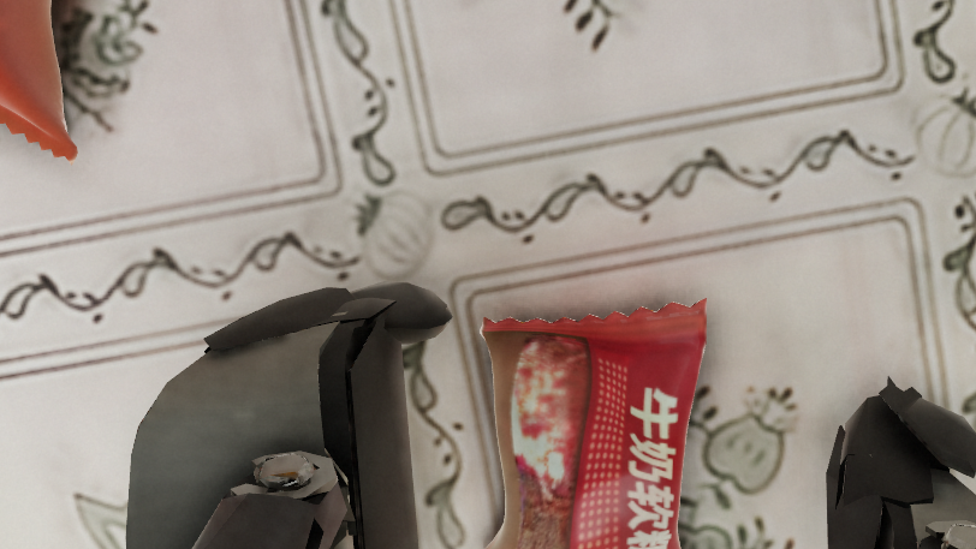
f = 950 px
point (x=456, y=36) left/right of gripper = Left.
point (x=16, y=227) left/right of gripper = Left.
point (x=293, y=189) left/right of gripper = Left.
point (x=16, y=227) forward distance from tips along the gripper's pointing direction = 19 mm.
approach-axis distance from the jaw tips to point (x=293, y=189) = 21 mm.
